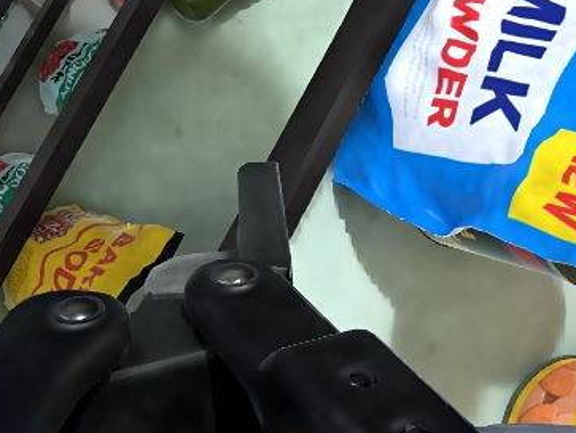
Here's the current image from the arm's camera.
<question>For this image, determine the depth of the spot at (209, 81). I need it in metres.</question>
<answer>Estimated at 0.678 m.</answer>
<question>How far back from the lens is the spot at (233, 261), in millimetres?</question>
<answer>The spot at (233, 261) sits about 125 mm away.</answer>
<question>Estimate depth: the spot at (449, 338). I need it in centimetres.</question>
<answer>About 41.9 cm.</answer>
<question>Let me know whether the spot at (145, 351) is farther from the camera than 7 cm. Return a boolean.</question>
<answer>True</answer>
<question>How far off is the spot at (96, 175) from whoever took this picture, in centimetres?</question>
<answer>65.1 cm from the camera.</answer>
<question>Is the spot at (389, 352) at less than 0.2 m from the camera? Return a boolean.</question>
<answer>True</answer>
